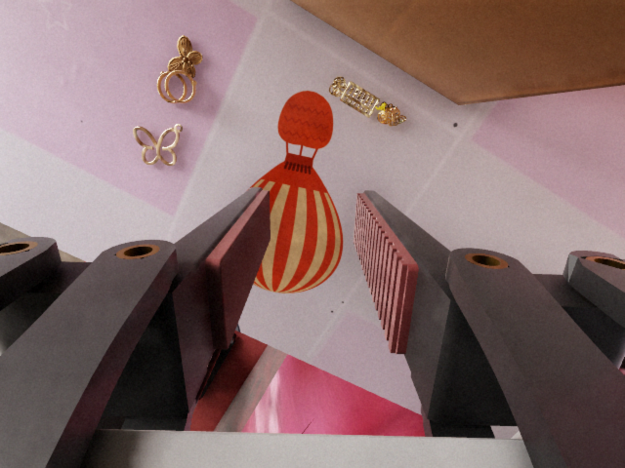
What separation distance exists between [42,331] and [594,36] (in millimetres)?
87

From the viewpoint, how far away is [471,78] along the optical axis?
3.81 inches

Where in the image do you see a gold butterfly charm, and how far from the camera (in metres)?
(158, 147), 0.140 metres

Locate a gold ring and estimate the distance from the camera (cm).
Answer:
[167,88], 12.9 cm

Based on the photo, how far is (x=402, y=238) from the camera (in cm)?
7.2

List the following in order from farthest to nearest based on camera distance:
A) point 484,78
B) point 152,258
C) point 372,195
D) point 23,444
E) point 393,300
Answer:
point 372,195, point 484,78, point 393,300, point 152,258, point 23,444

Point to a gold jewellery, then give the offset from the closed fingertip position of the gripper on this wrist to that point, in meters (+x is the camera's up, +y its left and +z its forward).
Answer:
(385, 104), offset (0.048, -0.031, 0.004)

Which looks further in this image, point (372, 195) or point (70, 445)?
point (372, 195)

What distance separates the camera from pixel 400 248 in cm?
6.8

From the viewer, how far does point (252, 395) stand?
551mm

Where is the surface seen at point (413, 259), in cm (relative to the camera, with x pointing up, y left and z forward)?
(-0.5, -2.0, 6.2)

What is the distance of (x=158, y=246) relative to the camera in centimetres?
5.0

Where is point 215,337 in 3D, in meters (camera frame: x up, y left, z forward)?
(-0.022, 0.020, 0.065)

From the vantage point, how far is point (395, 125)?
134mm

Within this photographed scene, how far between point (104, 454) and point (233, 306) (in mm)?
48

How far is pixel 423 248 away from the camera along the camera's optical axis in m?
0.07

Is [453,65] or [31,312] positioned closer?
[31,312]

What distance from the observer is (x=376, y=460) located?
0.077 feet

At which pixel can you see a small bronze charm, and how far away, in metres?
[187,56], 0.128 metres

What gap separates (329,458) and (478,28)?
0.273 ft

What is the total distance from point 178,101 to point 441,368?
0.14 meters
